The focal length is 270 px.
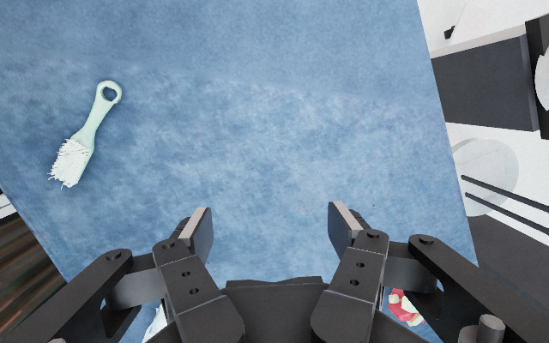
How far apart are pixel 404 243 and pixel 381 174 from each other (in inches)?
12.43

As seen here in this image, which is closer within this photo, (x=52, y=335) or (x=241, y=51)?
(x=52, y=335)

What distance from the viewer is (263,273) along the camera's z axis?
442 mm

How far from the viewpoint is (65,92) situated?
361mm

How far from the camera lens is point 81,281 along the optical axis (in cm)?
8.8

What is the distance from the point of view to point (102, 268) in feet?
0.31

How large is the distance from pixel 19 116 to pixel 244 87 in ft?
1.00

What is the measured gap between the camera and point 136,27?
0.35m

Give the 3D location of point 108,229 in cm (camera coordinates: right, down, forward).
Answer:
(-25.1, 8.8, 41.2)

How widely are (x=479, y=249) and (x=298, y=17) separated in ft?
2.39

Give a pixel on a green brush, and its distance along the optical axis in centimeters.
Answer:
[64,165], 37.1 centimeters

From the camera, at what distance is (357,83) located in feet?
1.23

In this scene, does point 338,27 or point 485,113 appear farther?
point 485,113

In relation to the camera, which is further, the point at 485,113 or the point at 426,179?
the point at 485,113

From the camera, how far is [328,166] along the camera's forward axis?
0.40 meters

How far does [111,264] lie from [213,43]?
32.7 cm

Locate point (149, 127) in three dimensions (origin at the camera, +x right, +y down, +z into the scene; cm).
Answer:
(-17.3, -6.1, 37.7)

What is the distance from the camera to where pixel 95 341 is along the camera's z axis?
0.08 metres
